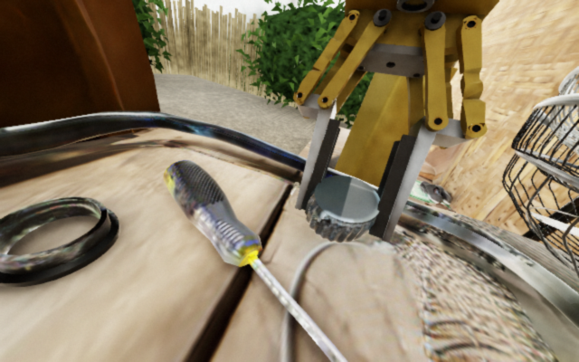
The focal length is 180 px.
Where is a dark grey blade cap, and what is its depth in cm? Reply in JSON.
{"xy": [337, 212], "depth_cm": 10.9}
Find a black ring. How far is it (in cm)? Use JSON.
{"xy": [109, 225], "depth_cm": 12.2}
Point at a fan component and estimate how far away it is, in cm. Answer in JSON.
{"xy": [538, 217], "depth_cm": 17.0}
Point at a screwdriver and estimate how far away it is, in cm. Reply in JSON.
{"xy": [212, 207], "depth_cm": 13.1}
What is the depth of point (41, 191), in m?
0.147
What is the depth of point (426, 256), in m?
0.165
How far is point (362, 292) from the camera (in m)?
0.128
